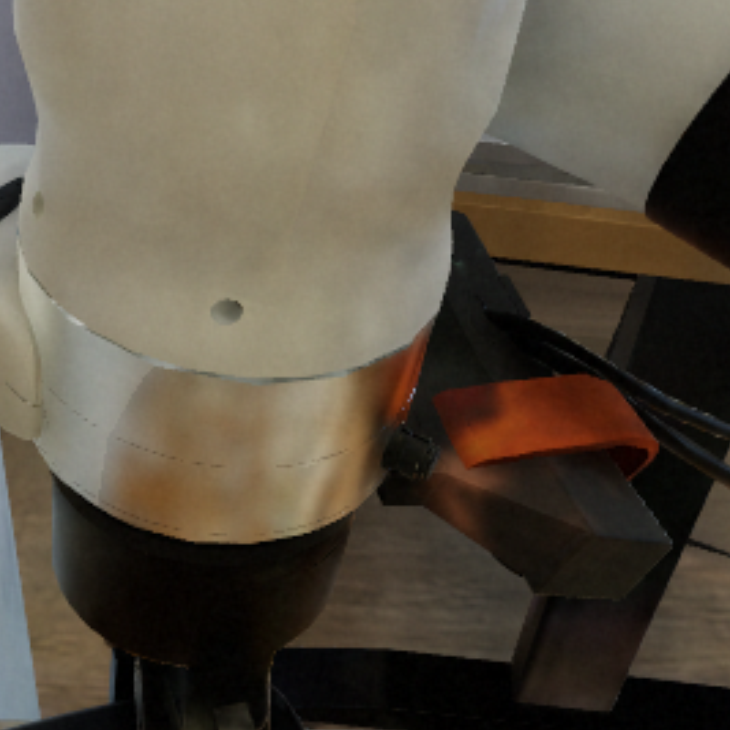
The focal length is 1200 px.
Measured from the camera, point <717, 515> is 1.62 meters away.
The estimated depth of point <449, 622> from the camera is 1.44 meters.
The estimated distance from point <362, 717> to point <559, 561> is 1.01 meters.
The additional distance from the camera to point <619, 274>, beyond point <717, 474>, is 1.54 meters.
Judging by eye, point <537, 509> is 0.27 meters from the camera.
Along the camera's viewing axis, point <362, 717> is 1.22 meters out.
Judging by eye, point <559, 561> is 0.27 meters from the camera.
